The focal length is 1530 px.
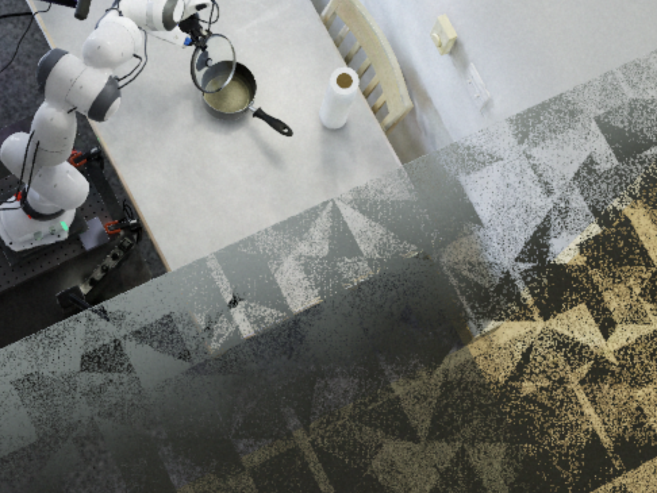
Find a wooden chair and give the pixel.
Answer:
[384, 52]

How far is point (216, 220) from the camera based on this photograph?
14.409ft

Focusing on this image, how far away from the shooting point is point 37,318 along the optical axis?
4.273 m

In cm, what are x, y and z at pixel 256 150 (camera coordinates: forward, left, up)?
(446.5, 21.0, 27.9)

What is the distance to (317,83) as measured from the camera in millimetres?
4547

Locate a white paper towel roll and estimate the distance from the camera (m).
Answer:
(341, 84), 4.348 m

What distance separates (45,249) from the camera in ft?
14.030

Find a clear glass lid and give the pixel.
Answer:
(222, 58)

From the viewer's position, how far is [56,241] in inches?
167.94

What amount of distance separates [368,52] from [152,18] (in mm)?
786

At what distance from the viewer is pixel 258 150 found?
14.653 feet

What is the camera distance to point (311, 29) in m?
4.593

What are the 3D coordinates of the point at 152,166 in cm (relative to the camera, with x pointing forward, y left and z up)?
(441.1, 50.7, 22.9)

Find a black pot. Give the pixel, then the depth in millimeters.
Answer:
[241, 99], 4498 millimeters

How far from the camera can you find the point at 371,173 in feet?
14.736

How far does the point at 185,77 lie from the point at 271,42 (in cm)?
27.9

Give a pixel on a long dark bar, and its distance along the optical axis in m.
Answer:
[118,251], 4.335 m

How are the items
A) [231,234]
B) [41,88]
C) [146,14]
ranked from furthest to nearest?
[231,234], [146,14], [41,88]

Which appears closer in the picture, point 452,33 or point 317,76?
point 452,33

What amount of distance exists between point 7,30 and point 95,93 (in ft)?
5.583

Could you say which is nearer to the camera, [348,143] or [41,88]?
[41,88]

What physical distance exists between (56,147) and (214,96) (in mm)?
815
